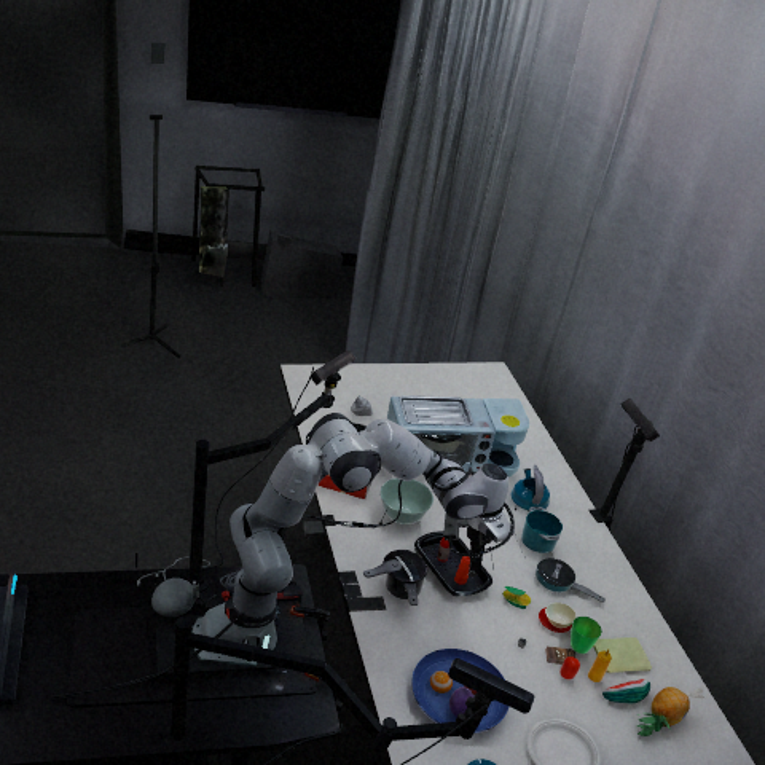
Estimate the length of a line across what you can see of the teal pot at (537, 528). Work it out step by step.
Actual span ~ 13.7 cm
Opposite edges: (535, 551), (548, 511)
Apparent span = sqrt((548 - 535)**2 + (551 - 511)**2) = 42 px
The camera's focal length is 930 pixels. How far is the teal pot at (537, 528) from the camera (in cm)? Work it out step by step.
Distance = focal length * actual span / apparent span = 930 * 13.7 / 42 = 303.4 cm
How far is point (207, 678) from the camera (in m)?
2.38
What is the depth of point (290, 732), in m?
2.28
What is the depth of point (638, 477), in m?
3.22
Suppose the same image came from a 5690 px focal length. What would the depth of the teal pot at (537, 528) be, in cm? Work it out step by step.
Distance = focal length * actual span / apparent span = 5690 * 13.7 / 42 = 1856.0 cm
